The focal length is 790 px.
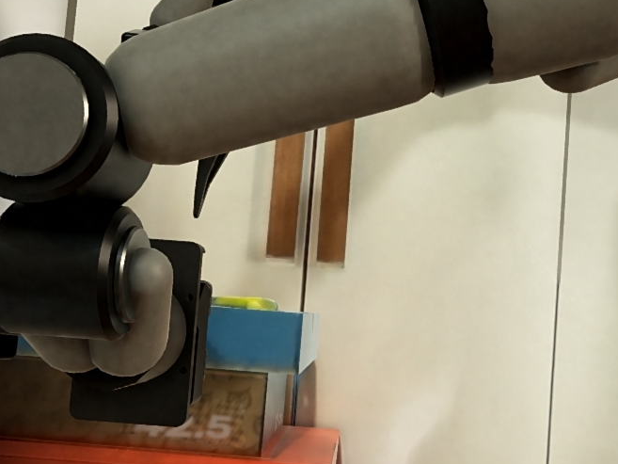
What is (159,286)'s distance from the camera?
0.337 metres

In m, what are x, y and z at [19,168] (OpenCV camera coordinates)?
(-0.105, -0.023, 0.294)

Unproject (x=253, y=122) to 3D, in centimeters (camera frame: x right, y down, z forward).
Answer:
(-2.1, -4.2, 30.5)

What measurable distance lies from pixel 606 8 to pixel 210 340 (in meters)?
0.347

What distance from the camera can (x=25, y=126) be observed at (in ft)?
0.968

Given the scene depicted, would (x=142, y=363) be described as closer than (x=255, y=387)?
Yes

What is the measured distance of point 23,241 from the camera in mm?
322

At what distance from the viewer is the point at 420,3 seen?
0.945 feet

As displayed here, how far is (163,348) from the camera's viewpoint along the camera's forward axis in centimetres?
38.5

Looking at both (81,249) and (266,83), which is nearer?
(266,83)

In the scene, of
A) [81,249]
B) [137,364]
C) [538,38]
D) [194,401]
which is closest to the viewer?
[538,38]

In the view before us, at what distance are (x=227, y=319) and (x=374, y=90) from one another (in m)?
0.276

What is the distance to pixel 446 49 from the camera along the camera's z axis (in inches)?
11.47

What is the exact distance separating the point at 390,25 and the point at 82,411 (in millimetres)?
277

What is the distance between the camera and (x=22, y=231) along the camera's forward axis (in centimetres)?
32.5

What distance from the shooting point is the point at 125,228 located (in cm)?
33.8

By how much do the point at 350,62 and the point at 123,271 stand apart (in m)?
0.125
